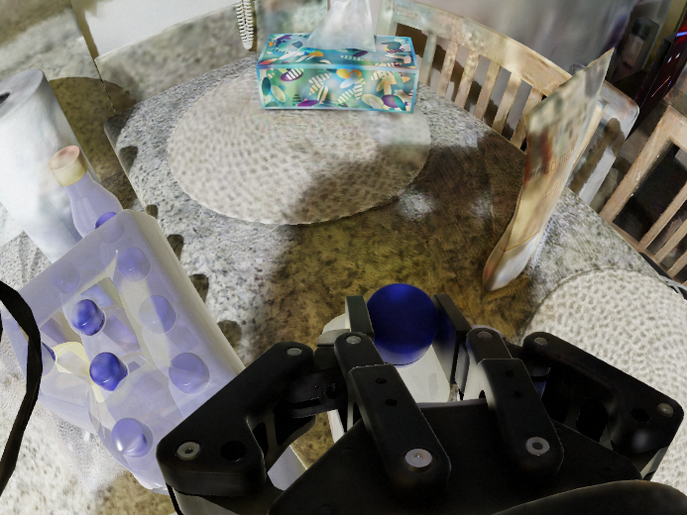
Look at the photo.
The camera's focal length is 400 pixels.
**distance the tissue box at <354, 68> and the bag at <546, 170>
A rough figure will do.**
32 cm.

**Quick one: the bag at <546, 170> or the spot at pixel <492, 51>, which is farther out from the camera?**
The spot at pixel <492, 51>.

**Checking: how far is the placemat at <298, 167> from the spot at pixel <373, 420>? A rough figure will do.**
45 cm.

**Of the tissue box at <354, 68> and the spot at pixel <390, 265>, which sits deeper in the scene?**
The tissue box at <354, 68>.

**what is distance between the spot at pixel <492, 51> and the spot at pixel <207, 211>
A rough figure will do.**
55 cm.

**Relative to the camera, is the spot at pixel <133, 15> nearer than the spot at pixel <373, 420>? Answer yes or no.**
No.

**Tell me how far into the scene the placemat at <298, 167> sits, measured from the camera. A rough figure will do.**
50 cm.

